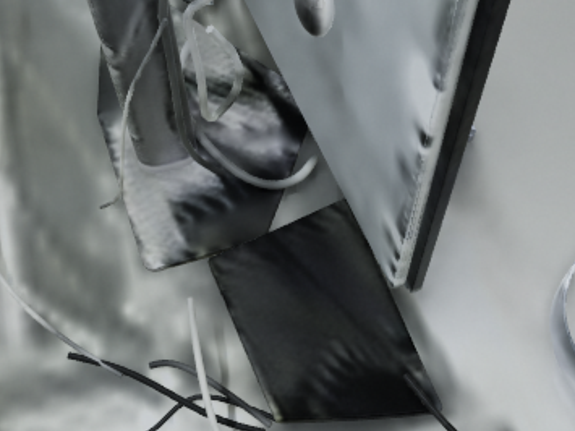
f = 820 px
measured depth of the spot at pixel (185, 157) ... 76.1 centimetres.
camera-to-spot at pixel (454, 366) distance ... 68.2 centimetres.
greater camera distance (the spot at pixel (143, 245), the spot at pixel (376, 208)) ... The spot at pixel (143, 245).
